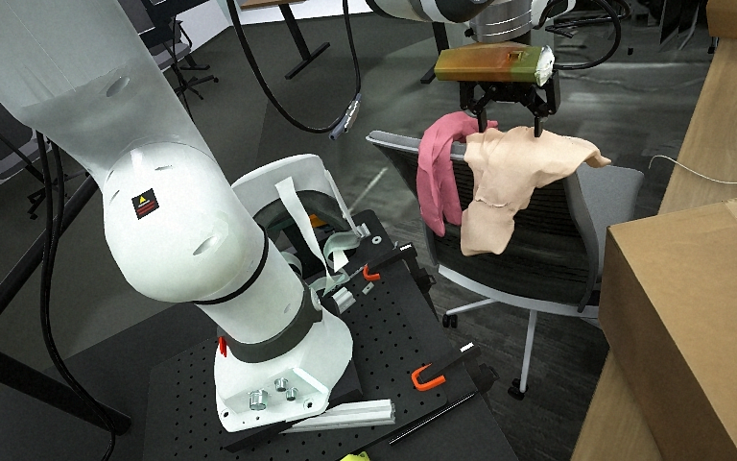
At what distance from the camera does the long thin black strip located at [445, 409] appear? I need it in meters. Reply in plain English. The distance between the lens and the long thin black strip located at [445, 409] is 0.556 m.
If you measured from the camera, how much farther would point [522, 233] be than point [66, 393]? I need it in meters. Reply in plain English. Relative to point [66, 393], point [522, 233] is further back by 0.398 m.
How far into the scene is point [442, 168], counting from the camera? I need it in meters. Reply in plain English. Point [442, 168] appears at a camera distance of 0.762 m.
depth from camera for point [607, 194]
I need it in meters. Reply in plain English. The depth at point [607, 194] is 1.168 m.
